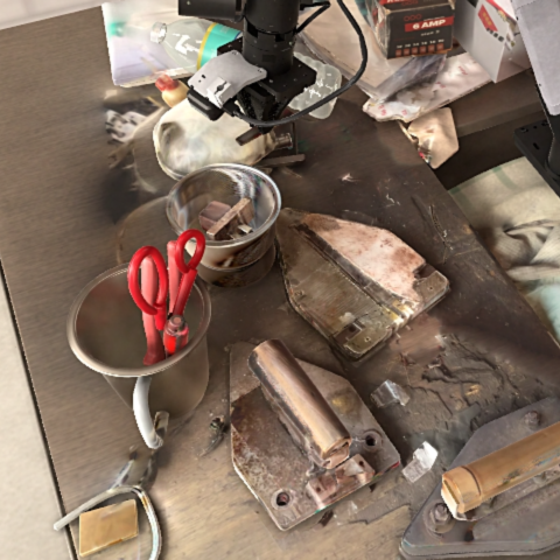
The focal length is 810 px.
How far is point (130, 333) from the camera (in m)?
0.91
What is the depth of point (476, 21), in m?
1.25
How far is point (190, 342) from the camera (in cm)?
79.8
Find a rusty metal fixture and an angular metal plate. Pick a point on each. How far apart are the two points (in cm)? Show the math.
Rusty metal fixture: pixel (328, 425), depth ≈ 80.7 cm
Angular metal plate: pixel (351, 273), depth ≈ 102.5 cm
Difference in the image plane ≈ 15.3 cm
Depth difference = 102.5 − 80.7 = 21.8 cm
Straight-line distance = √(difference in the image plane² + depth difference²) = √(15.3² + 21.8²) = 26.6 cm
